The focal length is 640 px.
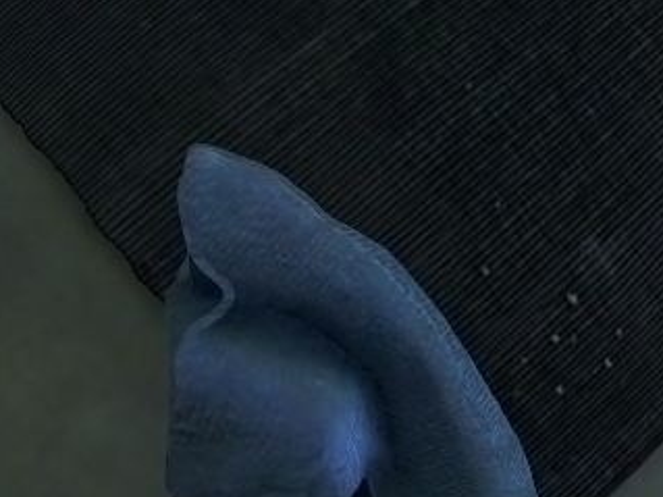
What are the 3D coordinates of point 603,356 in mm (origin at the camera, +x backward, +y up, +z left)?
(-236, -40, -109)

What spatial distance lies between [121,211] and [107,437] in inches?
3.38

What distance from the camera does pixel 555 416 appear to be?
234 mm

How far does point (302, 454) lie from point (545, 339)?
0.446ft

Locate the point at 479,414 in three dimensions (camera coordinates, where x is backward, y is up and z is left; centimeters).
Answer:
(-16.0, -4.3, -3.9)

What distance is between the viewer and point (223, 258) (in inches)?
5.86

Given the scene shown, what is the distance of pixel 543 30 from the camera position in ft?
0.774

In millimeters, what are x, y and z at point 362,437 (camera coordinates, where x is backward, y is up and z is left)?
(-157, -48, -8)

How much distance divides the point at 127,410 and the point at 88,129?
0.106 meters

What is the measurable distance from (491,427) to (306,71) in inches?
5.51

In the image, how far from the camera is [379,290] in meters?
0.150

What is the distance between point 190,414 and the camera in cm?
13.6

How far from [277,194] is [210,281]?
0.027 m

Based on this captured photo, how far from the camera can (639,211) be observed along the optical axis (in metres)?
0.238

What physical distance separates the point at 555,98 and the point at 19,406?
0.788 feet

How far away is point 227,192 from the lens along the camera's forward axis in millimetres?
148

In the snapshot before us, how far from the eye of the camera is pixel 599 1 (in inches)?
9.37

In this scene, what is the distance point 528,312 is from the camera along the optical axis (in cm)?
23.4
